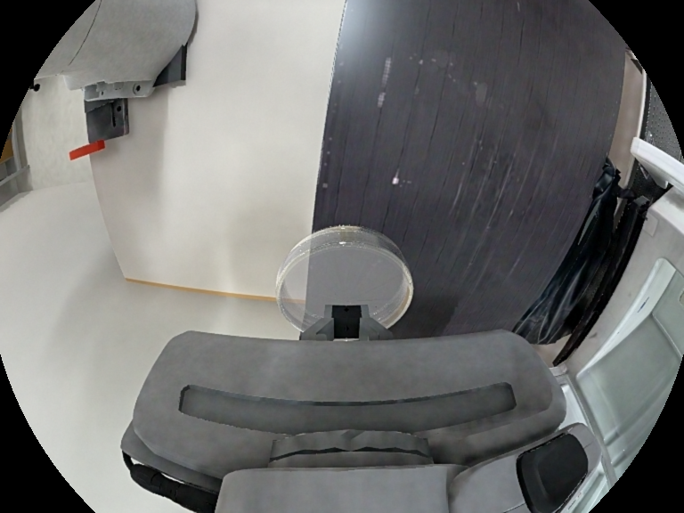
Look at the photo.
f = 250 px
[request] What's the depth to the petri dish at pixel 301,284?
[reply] The camera is 15.2 centimeters from the petri dish at pixel 301,284.
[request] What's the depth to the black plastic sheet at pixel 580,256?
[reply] The camera is 18.1 centimeters from the black plastic sheet at pixel 580,256.
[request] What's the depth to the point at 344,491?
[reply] The camera is 3.4 centimeters from the point at 344,491.
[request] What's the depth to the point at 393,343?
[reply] The camera is 11.4 centimeters from the point at 393,343.
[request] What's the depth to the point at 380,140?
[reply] The camera is 12.3 centimeters from the point at 380,140.
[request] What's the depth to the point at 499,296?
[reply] The camera is 20.1 centimeters from the point at 499,296.
